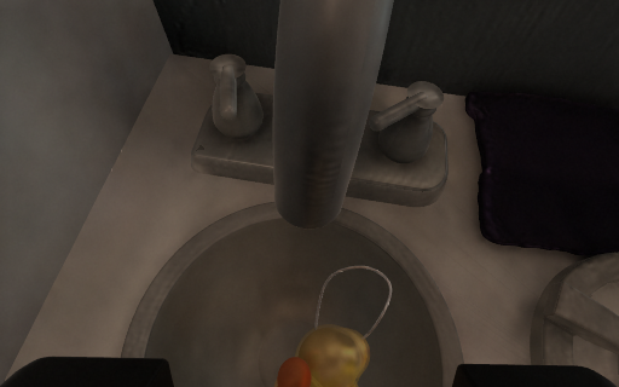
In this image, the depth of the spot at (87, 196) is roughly 188 millimeters.
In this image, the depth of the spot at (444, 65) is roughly 230 millimeters.
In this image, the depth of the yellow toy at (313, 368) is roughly 131 millimeters.
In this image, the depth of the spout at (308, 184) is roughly 75 millimeters.
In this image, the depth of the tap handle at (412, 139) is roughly 180 millimeters.
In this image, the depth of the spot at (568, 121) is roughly 227 millimeters.
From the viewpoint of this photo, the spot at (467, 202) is 205 millimeters away.
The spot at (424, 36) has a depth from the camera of 214 millimeters.
